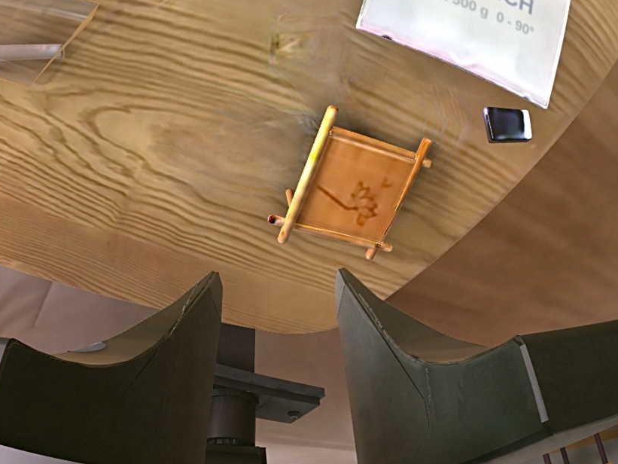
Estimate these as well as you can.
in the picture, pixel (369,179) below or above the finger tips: above
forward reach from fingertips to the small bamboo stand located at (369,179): 0.095 metres
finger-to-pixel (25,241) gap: 0.256 metres
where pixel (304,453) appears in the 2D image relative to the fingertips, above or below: below
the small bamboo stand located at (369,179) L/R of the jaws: right
